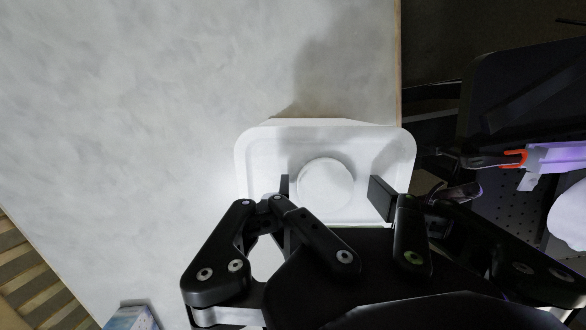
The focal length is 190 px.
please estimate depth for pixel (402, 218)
Estimated at 89 millimetres.

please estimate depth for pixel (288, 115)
Estimated at 310 millimetres.

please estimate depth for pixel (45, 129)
Estimated at 310 millimetres.

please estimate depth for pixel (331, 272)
Estimated at 66 millimetres.

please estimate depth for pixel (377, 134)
Estimated at 159 millimetres.

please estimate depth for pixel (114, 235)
Estimated at 382 millimetres.

